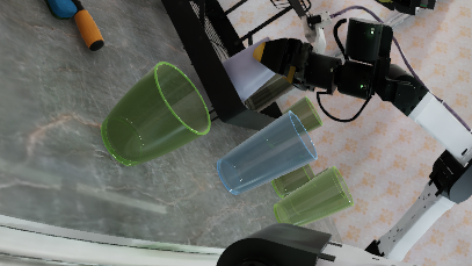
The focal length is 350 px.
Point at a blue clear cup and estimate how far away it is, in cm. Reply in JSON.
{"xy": [238, 165], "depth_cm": 51.1}
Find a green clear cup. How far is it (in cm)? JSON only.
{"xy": [166, 96], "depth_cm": 37.8}
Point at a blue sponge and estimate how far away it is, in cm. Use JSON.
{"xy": [60, 4], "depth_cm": 36.2}
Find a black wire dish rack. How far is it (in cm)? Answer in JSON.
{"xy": [207, 64], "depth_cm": 59.8}
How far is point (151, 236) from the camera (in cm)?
32.8
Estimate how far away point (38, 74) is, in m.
0.302
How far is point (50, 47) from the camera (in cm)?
33.6
